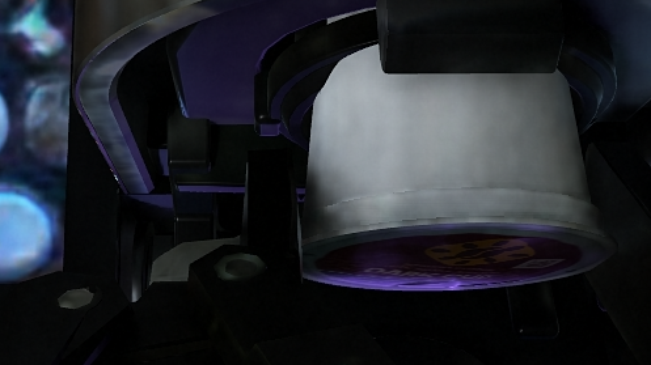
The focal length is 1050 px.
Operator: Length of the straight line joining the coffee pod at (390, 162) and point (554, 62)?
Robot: about 2.6 centimetres
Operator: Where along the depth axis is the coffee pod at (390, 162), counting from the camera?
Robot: about 14.3 centimetres
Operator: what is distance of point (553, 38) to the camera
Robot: about 14.1 centimetres
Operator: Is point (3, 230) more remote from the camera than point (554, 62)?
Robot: yep
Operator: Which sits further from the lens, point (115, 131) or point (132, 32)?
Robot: point (115, 131)
